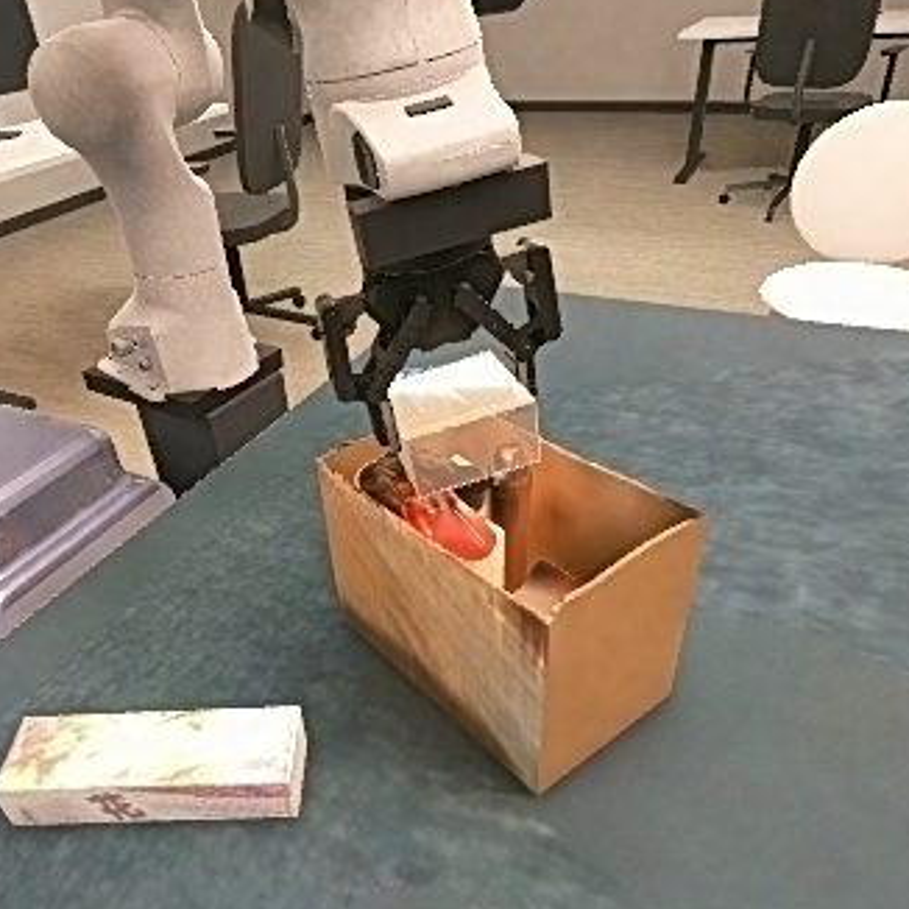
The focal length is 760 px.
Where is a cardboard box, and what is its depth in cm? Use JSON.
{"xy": [508, 665], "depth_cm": 44.7}
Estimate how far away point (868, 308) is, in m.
1.72
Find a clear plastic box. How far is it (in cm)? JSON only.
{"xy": [441, 453], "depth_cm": 45.8}
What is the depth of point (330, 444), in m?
0.86
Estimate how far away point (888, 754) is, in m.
0.50
